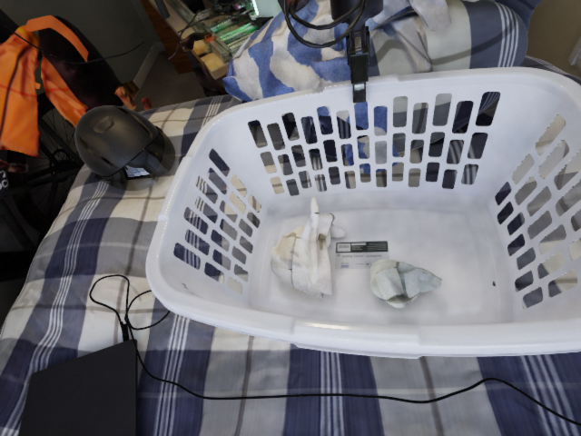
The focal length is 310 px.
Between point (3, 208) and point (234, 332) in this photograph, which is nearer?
point (234, 332)

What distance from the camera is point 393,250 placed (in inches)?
23.98

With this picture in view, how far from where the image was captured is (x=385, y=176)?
2.458 feet

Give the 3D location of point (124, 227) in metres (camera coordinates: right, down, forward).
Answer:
(-0.433, 0.025, 0.804)

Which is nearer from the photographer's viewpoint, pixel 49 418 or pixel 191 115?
pixel 49 418

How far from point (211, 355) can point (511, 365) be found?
509mm

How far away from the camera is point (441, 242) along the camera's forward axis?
0.594 m

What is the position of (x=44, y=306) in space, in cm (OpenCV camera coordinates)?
(-58.5, 21.1, 73.3)

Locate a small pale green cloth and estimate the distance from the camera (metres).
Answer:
(384, 277), 0.518 metres

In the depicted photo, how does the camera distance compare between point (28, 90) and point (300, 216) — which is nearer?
point (300, 216)

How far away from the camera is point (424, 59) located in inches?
22.76

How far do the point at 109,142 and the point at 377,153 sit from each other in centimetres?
69.1

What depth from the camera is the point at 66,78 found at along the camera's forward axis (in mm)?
1215

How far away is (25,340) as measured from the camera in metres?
0.693

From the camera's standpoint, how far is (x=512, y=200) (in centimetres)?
52.4

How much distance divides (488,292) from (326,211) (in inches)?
13.60

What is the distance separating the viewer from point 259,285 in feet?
2.122

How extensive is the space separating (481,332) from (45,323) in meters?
0.873

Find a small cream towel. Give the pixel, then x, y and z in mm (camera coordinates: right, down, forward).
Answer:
(310,259), at (35, 75, 559)

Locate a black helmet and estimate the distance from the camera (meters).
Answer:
(109, 132), 0.819 meters

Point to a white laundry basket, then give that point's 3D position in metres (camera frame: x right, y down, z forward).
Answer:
(399, 214), at (0.231, -0.007, 0.650)
